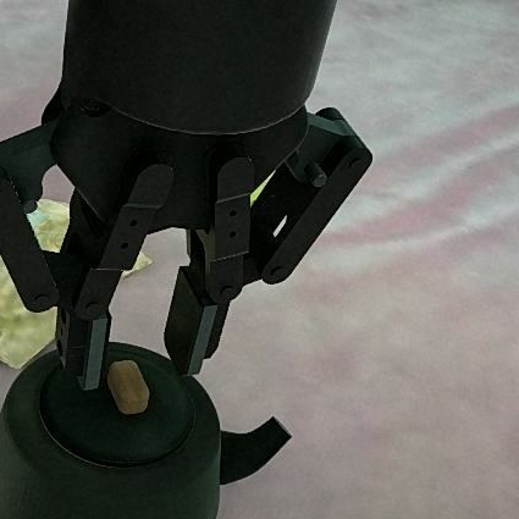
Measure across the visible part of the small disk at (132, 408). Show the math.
Actual span ≈ 6.0 cm
Endpoints: (39, 408), (193, 408)
Apparent span = 193 - 39 = 154 px
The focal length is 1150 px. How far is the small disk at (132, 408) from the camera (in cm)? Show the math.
Depth = focal length × actual span / apparent span = 1150 × 6.0 / 154 = 44.8 cm
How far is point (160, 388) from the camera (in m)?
0.446
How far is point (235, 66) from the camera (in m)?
0.302
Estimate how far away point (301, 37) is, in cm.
30.5
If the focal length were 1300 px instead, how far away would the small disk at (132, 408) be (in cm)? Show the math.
Depth = focal length × actual span / apparent span = 1300 × 6.0 / 154 = 50.6 cm
